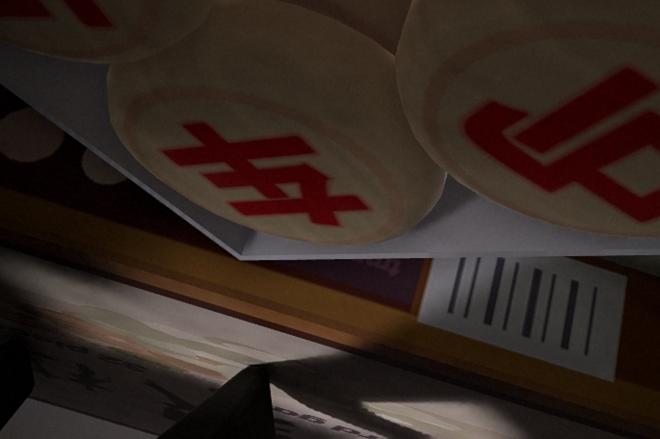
How far do I shift left or right to line up with the point at [4, 353]?
Roughly 72 mm left.
How far do I shift left or right to line up with the point at [194, 368]?
Roughly 40 mm left.
how far forward along the approach axis is the point at [4, 353] relative to the finger tips
About 13 mm.
